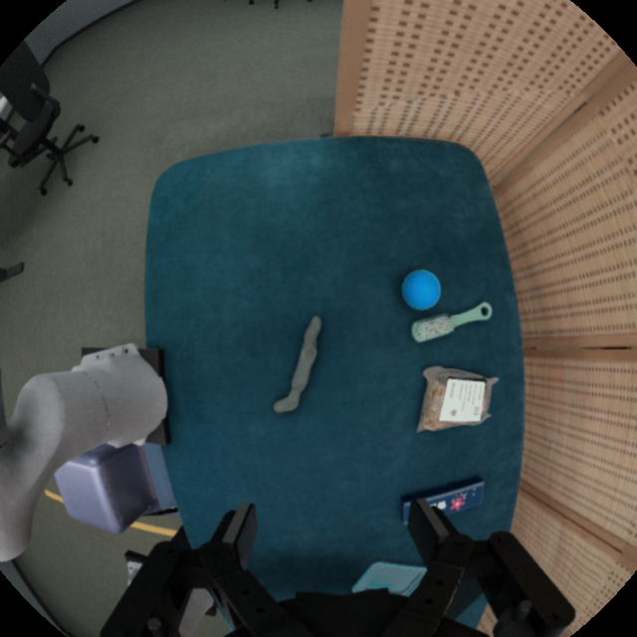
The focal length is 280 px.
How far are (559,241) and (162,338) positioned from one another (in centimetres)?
85.2

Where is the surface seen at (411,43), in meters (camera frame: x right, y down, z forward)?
(0.130, -0.385, 0.240)

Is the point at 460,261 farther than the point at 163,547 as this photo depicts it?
Yes

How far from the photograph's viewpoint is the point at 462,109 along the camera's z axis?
0.363 meters

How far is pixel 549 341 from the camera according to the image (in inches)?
21.98

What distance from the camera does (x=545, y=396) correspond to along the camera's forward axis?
57.6 cm

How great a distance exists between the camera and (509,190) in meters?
0.568

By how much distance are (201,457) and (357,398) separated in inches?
11.53

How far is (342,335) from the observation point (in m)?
0.441

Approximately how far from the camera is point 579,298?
43.4 cm

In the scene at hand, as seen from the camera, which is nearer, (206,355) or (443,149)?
(206,355)

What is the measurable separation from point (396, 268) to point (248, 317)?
0.844ft

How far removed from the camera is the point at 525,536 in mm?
559

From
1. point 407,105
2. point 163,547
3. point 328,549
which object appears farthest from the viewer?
point 328,549

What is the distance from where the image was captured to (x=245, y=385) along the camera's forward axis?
43.3cm

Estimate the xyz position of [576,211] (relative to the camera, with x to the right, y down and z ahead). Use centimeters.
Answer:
(54.2, -22.4, 37.7)

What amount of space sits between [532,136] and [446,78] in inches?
10.67
